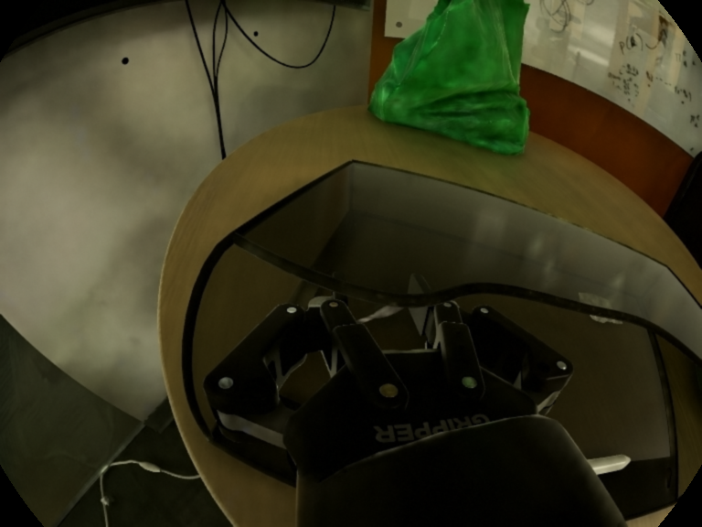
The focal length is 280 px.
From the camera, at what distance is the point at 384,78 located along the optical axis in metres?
0.40

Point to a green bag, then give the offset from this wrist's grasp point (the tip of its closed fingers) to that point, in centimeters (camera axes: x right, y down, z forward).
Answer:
[441, 86], offset (10.6, -25.1, 13.5)

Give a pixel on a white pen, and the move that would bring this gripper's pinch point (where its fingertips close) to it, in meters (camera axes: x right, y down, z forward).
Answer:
(595,461), offset (0.120, 0.096, -0.091)

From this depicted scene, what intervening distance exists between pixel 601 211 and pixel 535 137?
0.35 metres

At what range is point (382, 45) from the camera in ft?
2.65

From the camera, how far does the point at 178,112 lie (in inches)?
16.57

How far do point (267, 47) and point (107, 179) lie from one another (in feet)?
1.53

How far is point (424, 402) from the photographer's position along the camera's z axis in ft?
0.25

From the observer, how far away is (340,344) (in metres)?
0.10

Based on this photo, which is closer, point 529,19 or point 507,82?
point 507,82

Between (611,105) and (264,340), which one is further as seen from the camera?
(611,105)

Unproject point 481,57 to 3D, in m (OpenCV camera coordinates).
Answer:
(0.164, -0.260, 0.257)

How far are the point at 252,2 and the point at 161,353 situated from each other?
69.4cm

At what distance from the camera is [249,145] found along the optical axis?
373 millimetres

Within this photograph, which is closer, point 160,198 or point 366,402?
point 366,402

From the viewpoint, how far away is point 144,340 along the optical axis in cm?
54.9

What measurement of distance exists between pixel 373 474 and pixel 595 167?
0.80 m

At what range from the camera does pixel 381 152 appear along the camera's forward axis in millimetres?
360

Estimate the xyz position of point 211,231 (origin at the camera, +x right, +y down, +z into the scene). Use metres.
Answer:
(-0.124, -0.028, 0.226)
